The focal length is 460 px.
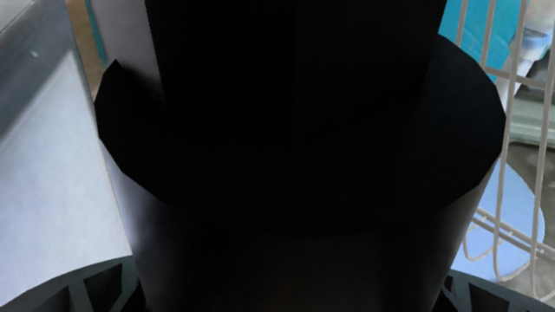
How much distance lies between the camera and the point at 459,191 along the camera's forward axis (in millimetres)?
37

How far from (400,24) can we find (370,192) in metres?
0.015

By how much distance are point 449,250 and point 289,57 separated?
24 millimetres

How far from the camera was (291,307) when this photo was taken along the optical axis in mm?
40

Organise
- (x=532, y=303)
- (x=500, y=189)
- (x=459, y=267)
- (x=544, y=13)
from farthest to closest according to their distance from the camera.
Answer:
(x=459, y=267) > (x=544, y=13) > (x=500, y=189) > (x=532, y=303)

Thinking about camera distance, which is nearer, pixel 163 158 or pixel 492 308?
pixel 163 158

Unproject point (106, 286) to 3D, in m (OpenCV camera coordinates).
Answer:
(-0.033, 0.025, 0.089)

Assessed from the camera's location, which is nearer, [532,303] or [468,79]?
[468,79]

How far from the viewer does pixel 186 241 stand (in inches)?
1.49

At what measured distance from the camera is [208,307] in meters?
0.044

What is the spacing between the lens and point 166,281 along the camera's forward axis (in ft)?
0.149

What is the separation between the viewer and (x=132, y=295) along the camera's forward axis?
0.251 feet

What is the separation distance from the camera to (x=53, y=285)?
79 mm

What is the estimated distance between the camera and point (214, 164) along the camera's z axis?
0.129ft

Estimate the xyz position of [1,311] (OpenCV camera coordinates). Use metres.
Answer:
(-0.043, 0.024, 0.071)

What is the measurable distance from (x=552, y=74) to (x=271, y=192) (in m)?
0.079
